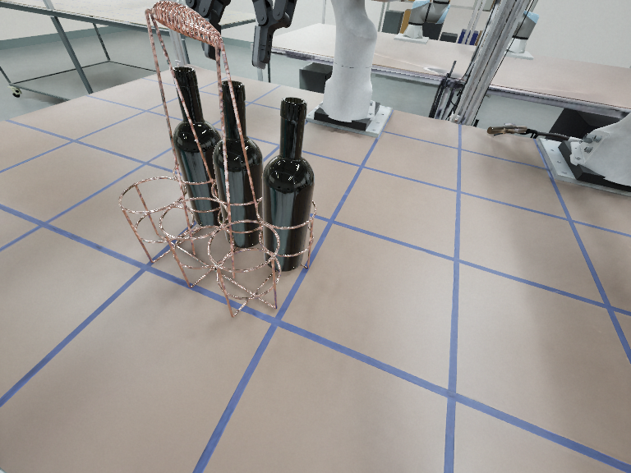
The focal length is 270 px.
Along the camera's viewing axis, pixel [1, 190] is 542 millimetres out.
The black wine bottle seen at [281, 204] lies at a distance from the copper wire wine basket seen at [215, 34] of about 181 millimetres.
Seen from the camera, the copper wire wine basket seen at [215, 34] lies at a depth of 230 millimetres.
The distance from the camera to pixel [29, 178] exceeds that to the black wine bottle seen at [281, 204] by 230 millimetres.
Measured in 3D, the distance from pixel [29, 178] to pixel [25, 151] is 140 millimetres.
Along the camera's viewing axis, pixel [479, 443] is 299 millimetres out.
